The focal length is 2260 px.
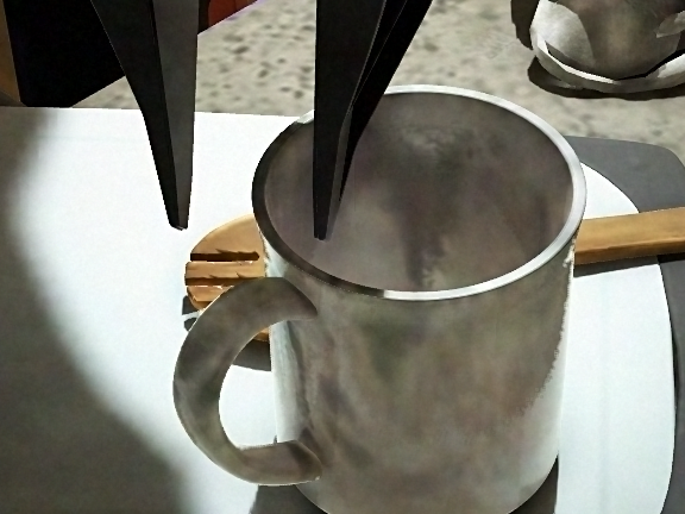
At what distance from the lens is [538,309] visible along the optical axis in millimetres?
614

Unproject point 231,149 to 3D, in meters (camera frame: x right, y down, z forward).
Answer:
(-0.039, -0.038, 0.798)

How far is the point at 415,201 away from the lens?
68.2cm

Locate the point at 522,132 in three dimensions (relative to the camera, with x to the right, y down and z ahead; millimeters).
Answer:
(52, -36, 649)

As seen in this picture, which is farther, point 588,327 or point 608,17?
point 608,17

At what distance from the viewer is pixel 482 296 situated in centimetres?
59.3

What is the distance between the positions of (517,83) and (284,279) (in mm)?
249

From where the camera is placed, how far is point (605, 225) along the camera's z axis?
0.752 metres

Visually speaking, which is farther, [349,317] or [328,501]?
[328,501]

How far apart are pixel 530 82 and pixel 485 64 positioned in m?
0.020

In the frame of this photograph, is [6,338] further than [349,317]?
Yes

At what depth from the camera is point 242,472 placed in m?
0.627

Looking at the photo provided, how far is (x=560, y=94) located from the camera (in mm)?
832

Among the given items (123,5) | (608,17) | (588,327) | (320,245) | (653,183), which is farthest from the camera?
(608,17)

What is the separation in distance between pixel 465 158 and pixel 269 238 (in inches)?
3.30

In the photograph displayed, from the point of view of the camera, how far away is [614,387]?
70.5cm

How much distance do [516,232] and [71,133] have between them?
0.204 metres

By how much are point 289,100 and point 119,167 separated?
0.076 meters

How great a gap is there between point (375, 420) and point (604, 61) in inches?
9.97

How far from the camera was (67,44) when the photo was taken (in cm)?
124.0

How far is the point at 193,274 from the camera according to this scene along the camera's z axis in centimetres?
73.4

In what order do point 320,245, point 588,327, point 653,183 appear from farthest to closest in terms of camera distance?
point 653,183 → point 588,327 → point 320,245

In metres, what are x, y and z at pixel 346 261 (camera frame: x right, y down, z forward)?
(0.001, 0.001, 0.690)
